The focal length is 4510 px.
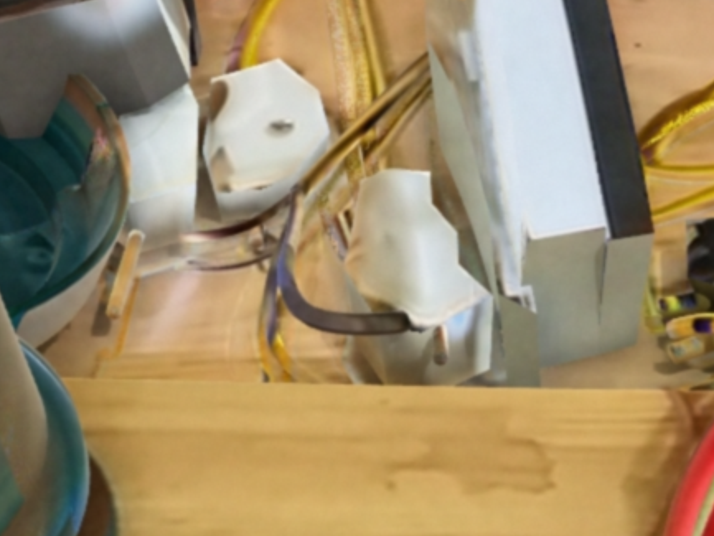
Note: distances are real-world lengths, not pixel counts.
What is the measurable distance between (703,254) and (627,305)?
25mm

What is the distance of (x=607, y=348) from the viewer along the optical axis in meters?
1.001

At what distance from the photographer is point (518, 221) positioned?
0.982 m

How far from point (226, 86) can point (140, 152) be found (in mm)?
37

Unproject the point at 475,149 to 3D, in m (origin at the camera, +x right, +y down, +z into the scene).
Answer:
(0.027, -0.027, 1.016)

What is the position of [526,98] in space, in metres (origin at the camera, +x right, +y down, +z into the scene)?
(0.038, -0.038, 1.008)

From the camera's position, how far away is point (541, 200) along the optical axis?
98.1cm

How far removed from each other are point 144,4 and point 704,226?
142 millimetres

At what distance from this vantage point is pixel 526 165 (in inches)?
38.98

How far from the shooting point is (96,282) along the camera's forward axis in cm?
102.3

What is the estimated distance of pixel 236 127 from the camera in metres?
1.060

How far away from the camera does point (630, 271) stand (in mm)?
983

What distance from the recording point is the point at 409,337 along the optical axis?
989mm

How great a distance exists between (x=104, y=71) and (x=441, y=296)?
0.108 m
